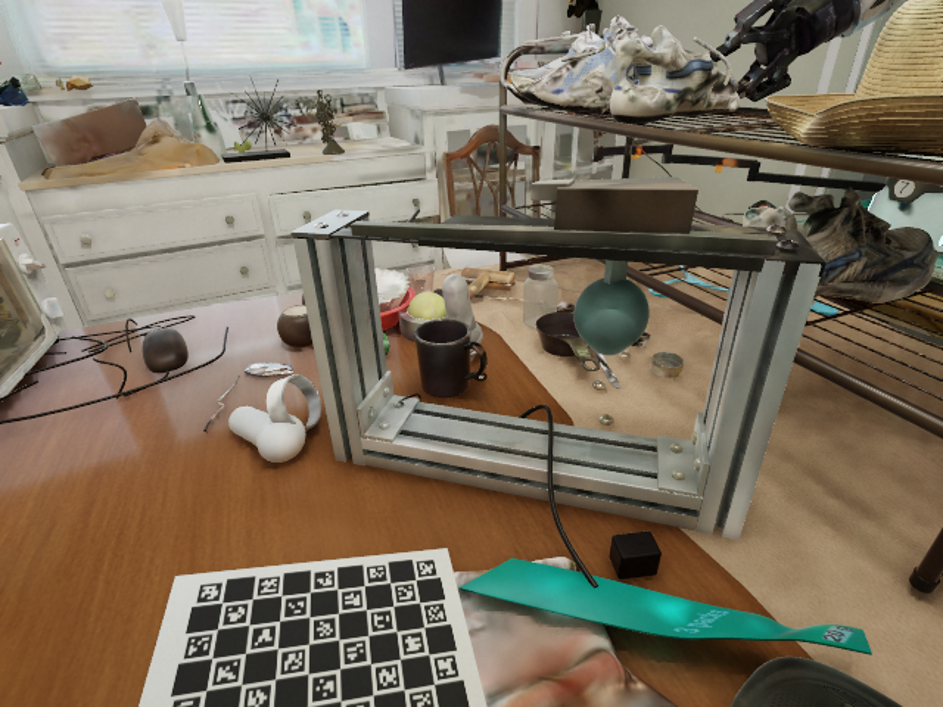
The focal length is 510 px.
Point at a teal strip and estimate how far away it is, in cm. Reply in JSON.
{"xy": [575, 601], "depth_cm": 39.3}
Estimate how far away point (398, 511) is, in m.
0.514
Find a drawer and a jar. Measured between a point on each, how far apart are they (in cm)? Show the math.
Drawer: at (152, 273), depth ≈ 182.6 cm
Jar: at (537, 305), depth ≈ 82.1 cm
Difference in the image plane ≈ 125.7 cm
Depth difference = 182.6 − 82.1 = 100.5 cm
Total distance = √(difference in the image plane² + depth difference²) = √(125.7² + 100.5²) = 160.9 cm
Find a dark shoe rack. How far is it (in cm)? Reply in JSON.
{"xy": [908, 170], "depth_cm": 36.1}
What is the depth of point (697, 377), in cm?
71.3
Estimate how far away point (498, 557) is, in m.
0.465
